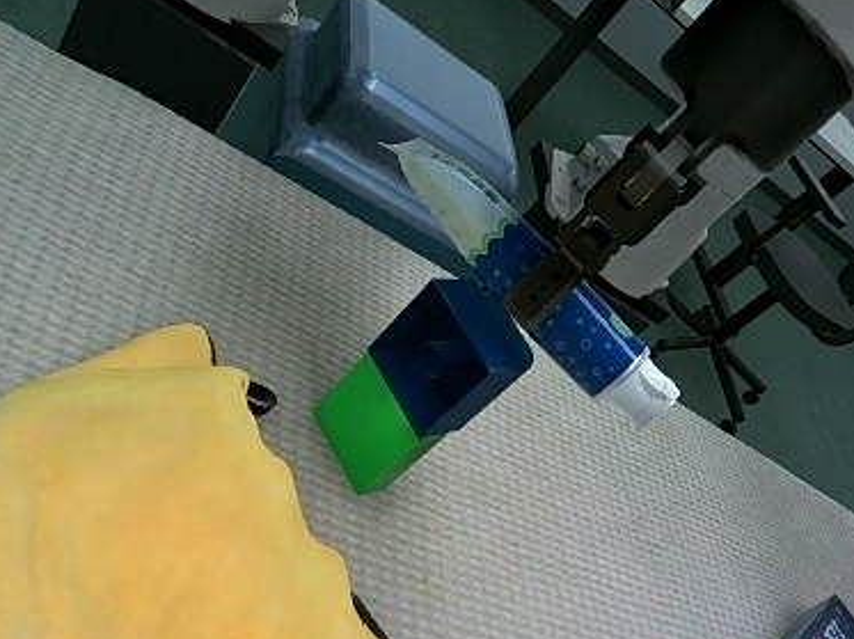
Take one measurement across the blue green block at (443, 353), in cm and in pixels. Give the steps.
Physical size ≈ 7.2 cm
Opposite edges: (405, 309), (489, 405)
Size in pixels = √((489 − 405)² + (405 − 309)²) = 128 px
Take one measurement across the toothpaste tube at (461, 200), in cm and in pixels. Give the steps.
Physical size ≈ 3.3 cm
Opposite edges: (439, 222), (484, 178)
Size in pixels = √((484 − 439)² + (222 − 178)²) = 63 px
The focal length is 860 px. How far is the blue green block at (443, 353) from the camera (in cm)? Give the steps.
Depth = focal length × physical size / size in pixels = 860 × 7.2 / 128 = 48.4 cm
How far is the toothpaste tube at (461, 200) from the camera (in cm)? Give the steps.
Depth = focal length × physical size / size in pixels = 860 × 3.3 / 63 = 45.0 cm
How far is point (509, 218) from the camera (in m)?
0.43
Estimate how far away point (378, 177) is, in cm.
85.0
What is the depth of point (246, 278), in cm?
56.4
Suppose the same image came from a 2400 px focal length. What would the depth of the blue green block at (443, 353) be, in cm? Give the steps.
Depth = focal length × physical size / size in pixels = 2400 × 7.2 / 128 = 135.0 cm
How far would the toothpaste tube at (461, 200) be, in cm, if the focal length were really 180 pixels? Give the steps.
Depth = focal length × physical size / size in pixels = 180 × 3.3 / 63 = 9.4 cm
